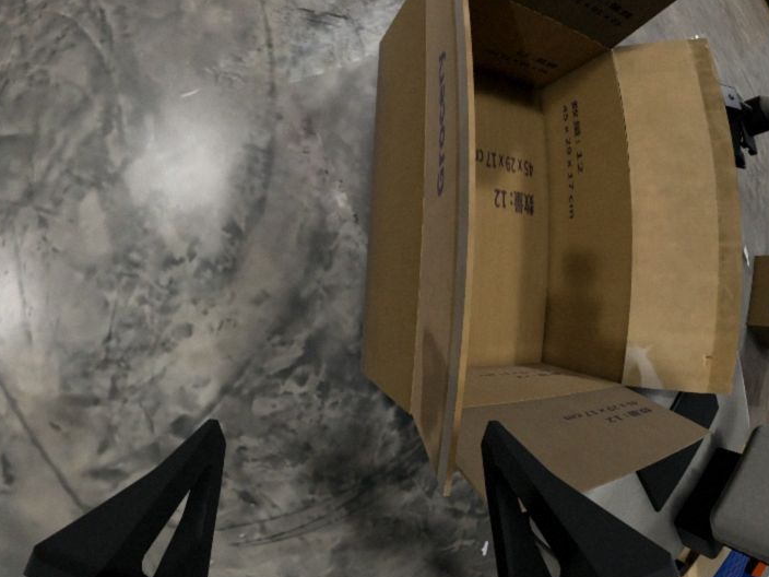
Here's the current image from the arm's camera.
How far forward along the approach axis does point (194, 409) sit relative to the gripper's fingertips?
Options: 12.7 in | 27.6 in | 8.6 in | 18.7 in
8.6 in

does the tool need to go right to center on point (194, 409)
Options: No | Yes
No

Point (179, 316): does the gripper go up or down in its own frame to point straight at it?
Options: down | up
down

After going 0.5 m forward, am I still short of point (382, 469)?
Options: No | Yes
No

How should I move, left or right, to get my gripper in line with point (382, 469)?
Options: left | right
right

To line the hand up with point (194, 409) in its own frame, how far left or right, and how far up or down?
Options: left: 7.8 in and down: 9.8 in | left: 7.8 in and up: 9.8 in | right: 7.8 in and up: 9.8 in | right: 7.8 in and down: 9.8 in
left: 7.8 in and down: 9.8 in

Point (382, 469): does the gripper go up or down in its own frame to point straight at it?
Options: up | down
down

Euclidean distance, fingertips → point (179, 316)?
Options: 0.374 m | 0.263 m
0.374 m

